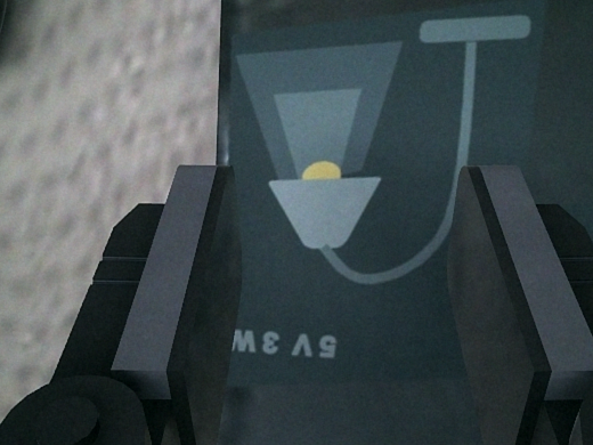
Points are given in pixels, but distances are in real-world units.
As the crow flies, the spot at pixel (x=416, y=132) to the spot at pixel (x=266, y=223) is 1.4 inches.
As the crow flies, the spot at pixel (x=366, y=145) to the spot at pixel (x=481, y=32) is 1.3 inches.
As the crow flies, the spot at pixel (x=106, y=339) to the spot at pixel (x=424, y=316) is 3.2 inches.
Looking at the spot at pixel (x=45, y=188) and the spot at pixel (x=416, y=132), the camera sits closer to the spot at pixel (x=416, y=132).
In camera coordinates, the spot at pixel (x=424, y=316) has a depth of 5.6 inches.
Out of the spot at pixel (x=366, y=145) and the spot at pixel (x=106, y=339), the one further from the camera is the spot at pixel (x=366, y=145).
